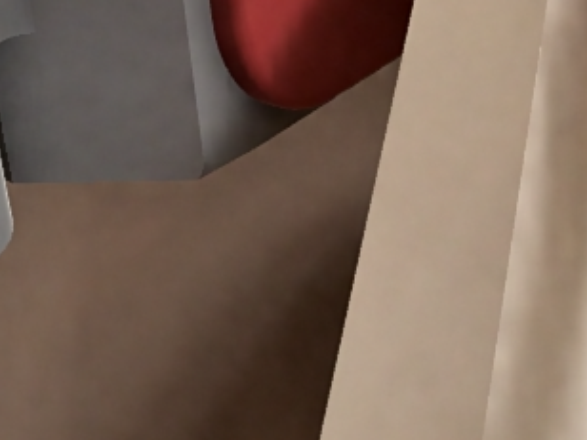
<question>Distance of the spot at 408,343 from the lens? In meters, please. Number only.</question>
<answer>0.083</answer>
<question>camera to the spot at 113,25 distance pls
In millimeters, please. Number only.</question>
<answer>106</answer>
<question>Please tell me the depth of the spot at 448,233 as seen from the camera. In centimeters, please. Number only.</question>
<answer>8.7</answer>
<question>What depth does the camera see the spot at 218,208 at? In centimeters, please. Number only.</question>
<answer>14.9</answer>
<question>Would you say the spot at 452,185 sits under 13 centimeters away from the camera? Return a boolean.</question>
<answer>True</answer>
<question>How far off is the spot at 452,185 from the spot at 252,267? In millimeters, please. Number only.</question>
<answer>56</answer>
